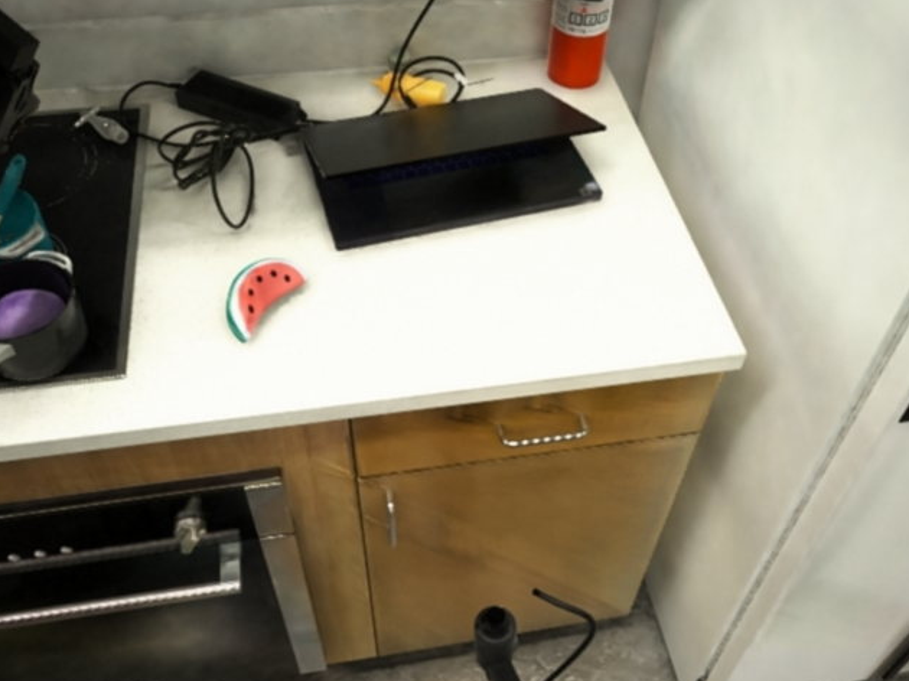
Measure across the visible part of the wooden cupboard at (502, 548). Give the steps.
Physical span ≈ 44.9 cm
Edge pixels: (368, 566), (662, 527)
Span in the image = √((662 − 368)² + (566 − 527)²) = 297 px
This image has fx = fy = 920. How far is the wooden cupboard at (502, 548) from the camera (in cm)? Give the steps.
Distance from the camera = focal length × physical span ÷ span in the image = 920 × 44.9 ÷ 297 = 139.1 cm
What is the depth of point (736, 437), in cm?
128.3
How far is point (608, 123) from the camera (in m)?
1.328
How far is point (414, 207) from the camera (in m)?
1.170
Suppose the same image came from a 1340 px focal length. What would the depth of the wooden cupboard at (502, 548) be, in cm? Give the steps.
Distance from the camera = focal length × physical span ÷ span in the image = 1340 × 44.9 ÷ 297 = 202.6 cm
